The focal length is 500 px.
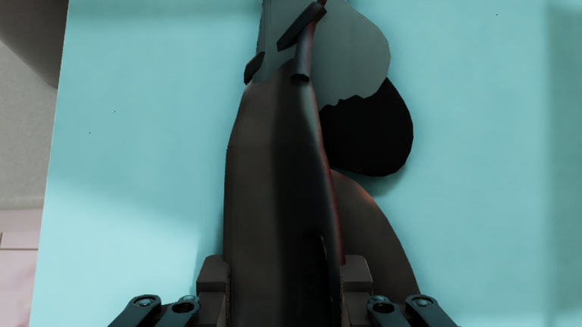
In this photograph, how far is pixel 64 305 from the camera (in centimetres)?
15.3

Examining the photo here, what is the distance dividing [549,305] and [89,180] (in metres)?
0.15

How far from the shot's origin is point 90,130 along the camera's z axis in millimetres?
169

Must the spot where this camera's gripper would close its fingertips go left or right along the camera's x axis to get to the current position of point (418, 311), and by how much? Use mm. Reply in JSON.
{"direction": "right", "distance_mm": 31}

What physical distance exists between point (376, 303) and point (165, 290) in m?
0.07

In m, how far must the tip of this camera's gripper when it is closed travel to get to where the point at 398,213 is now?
0.04

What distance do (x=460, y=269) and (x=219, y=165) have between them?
0.278 ft

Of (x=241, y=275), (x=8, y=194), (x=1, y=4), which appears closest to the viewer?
(x=241, y=275)

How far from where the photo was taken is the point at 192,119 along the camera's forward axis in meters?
0.17

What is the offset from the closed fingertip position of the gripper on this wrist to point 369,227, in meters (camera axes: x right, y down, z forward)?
(0.026, -0.017, 0.007)

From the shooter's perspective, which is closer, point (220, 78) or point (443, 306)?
point (443, 306)

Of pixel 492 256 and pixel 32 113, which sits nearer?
pixel 492 256

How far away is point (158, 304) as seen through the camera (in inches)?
4.66

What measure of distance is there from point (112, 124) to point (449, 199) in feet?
0.38

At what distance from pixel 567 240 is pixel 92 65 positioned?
6.72 inches

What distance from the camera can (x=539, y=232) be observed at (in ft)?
0.53

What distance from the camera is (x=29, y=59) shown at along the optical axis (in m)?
0.60

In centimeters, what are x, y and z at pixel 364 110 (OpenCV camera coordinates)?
(2.4, -1.7, 16.2)

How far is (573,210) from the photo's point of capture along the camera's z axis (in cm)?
16.4

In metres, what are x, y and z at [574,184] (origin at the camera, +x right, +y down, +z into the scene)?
(0.094, 0.007, 0.167)

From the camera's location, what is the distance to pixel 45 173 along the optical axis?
0.65 metres

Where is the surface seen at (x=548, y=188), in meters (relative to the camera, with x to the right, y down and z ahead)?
(0.086, 0.008, 0.166)

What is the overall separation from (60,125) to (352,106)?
9.9cm

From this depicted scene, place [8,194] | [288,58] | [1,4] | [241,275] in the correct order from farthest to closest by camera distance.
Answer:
[8,194]
[1,4]
[288,58]
[241,275]

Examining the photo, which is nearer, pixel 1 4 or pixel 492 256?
pixel 492 256

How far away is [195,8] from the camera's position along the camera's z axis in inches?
7.19
